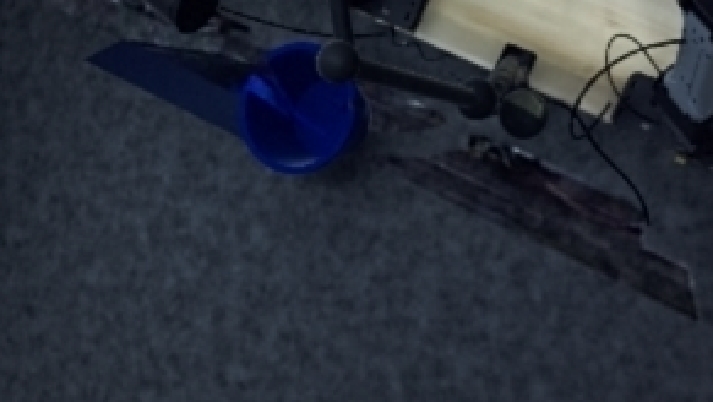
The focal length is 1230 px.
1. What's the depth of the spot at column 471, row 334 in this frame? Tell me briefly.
Around 245 cm.
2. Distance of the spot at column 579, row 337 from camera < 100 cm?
no
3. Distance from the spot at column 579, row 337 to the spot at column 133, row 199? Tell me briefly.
Around 109 cm, point to point.
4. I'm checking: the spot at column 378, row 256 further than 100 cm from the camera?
yes
